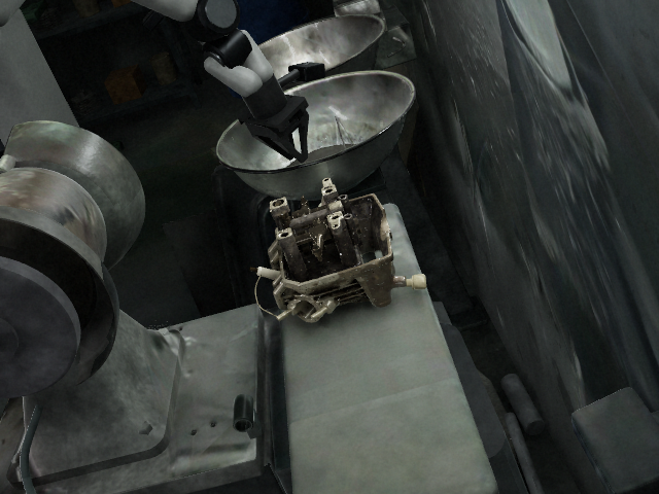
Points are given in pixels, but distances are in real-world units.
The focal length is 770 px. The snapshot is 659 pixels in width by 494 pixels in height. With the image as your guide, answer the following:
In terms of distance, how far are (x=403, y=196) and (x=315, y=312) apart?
125.1cm

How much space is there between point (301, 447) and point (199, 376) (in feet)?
0.81

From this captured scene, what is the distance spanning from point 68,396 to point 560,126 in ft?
2.19

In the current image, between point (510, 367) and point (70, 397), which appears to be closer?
point (70, 397)

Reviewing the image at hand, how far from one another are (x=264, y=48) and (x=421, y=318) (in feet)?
3.13

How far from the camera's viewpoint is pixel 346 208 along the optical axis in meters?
0.77

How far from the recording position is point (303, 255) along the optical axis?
0.79 m

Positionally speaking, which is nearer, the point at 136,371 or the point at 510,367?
the point at 136,371

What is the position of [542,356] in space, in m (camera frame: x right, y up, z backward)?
(0.438, -0.226, -1.579)

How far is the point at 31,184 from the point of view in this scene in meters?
0.72

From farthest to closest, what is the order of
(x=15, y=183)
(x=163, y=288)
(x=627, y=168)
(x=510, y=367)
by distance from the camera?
(x=163, y=288), (x=510, y=367), (x=627, y=168), (x=15, y=183)

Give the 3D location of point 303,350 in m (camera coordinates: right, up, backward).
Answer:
(-0.025, -0.100, -0.738)

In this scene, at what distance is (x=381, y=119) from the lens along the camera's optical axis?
1216 millimetres

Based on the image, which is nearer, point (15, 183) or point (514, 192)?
point (15, 183)

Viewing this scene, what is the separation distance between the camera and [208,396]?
0.82m

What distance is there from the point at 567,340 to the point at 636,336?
0.37m

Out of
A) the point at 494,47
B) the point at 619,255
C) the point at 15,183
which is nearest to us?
the point at 15,183

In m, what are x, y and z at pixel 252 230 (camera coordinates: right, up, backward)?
(-0.195, 0.043, -1.948)

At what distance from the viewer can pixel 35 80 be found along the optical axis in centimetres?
130.9

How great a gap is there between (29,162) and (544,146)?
681 mm

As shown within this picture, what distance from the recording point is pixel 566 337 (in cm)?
130.6

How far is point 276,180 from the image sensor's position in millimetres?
1059

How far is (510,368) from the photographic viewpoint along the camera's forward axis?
1.98 meters
